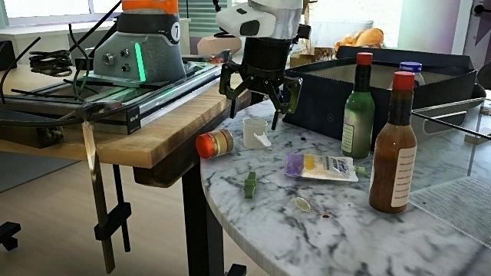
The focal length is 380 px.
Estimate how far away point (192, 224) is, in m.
0.903
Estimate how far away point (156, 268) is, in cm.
151.5
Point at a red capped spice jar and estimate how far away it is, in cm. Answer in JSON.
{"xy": [223, 142], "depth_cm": 65.7}
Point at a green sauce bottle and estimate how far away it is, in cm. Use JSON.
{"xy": [364, 117], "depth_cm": 62.7}
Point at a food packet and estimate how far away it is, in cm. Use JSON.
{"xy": [337, 172], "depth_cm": 57.6}
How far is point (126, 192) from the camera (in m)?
2.105
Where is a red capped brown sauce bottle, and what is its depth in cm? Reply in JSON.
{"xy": [391, 167], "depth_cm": 46.9}
